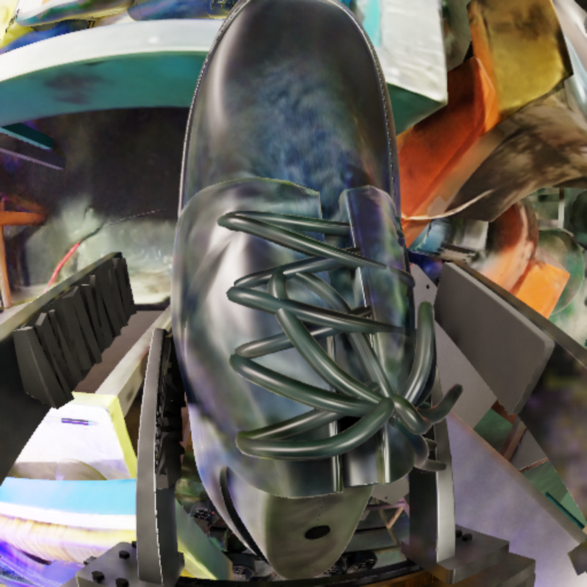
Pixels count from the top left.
The spot at pixel 106,491 and the spot at pixel 211,557, which one is more close to the robot fingers?
Answer: the spot at pixel 106,491
Before grasping the spot at pixel 170,22, should you move the gripper right? (Y/N)
Answer: N
How far vertically does the spot at pixel 170,22 sit from the gripper's forward line, in the gripper's own frame?
Answer: 0.21 metres up
Looking down the gripper's axis, how far ahead of the tips is the spot at pixel 170,22?
Answer: 0.22 metres
